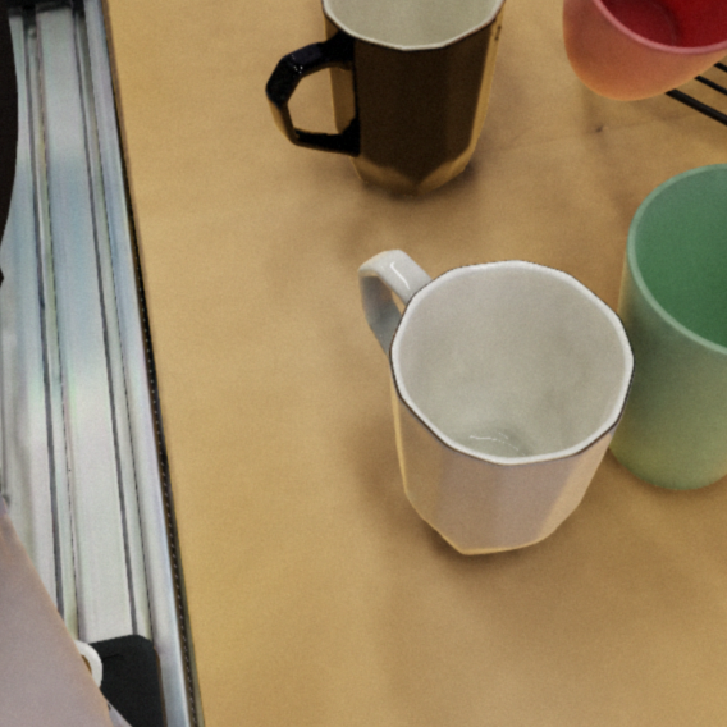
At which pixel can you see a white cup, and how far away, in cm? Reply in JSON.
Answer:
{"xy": [525, 333], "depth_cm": 41.2}

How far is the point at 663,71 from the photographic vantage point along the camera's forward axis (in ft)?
1.31

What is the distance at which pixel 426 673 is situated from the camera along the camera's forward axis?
0.42 m

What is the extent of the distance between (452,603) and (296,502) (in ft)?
0.27

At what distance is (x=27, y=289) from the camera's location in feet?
1.72

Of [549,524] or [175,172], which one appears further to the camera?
[175,172]

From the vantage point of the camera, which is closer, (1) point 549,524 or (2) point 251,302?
(1) point 549,524

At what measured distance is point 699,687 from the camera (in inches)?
16.28

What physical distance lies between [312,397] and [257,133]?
0.568 ft

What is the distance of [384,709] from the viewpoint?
41.2 centimetres

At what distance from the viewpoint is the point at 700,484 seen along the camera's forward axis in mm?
451

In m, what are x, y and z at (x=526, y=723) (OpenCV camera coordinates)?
(0.064, 0.141, 0.408)

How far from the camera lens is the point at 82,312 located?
1.697 feet

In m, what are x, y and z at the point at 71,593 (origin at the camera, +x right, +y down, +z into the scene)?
(-0.127, 0.100, 0.450)

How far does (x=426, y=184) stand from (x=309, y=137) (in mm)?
72

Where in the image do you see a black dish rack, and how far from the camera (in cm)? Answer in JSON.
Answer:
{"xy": [705, 111], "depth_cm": 55.6}

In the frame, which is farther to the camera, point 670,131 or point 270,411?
point 670,131

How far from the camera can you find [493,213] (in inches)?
21.38

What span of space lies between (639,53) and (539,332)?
0.363 ft
